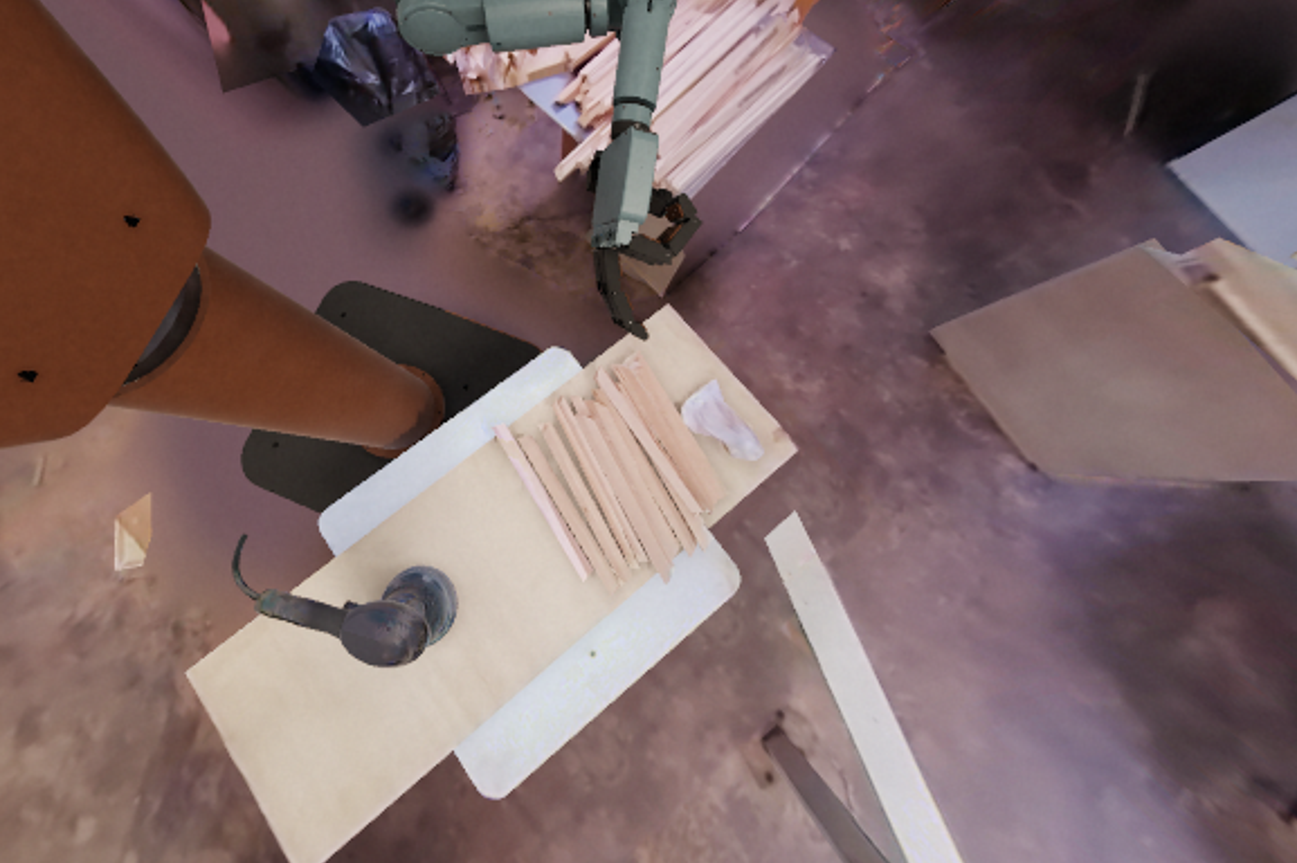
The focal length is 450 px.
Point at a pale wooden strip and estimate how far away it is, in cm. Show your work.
Position in the image: (547, 502)
Edges: (497, 425), (588, 576)
Size in pixels = √((588 − 497)² + (576 − 425)²) = 176 px
True size ≈ 27.9 cm
Depth = focal length × true size ÷ size in pixels = 450 × 27.9 ÷ 176 = 71.3 cm
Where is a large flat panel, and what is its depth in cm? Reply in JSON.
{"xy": [1131, 351], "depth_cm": 86.5}
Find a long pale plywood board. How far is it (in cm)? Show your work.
Position in the image: (311, 776)
Edges: (409, 502), (550, 665)
Size in pixels = √((550 − 409)² + (665 − 502)²) = 216 px
True size ≈ 33.3 cm
Depth = focal length × true size ÷ size in pixels = 450 × 33.3 ÷ 216 = 69.4 cm
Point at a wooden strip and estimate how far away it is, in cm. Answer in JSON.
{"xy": [751, 48], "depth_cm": 82.7}
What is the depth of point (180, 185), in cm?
29.4
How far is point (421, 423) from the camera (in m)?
0.85
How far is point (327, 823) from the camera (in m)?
0.63
